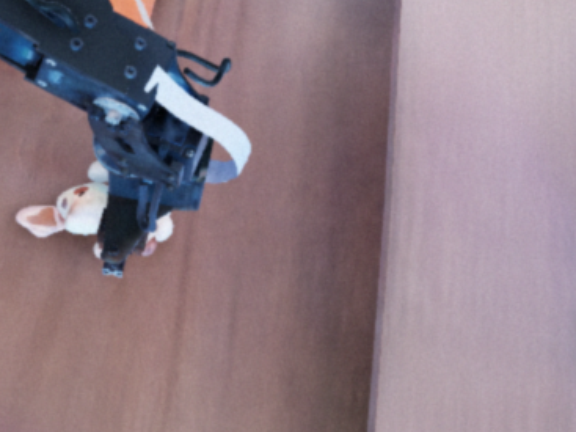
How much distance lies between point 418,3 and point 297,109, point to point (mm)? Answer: 140 millimetres
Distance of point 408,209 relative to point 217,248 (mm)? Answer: 159 millimetres
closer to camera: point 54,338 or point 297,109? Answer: point 54,338
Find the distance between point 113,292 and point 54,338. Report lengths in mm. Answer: 43 millimetres
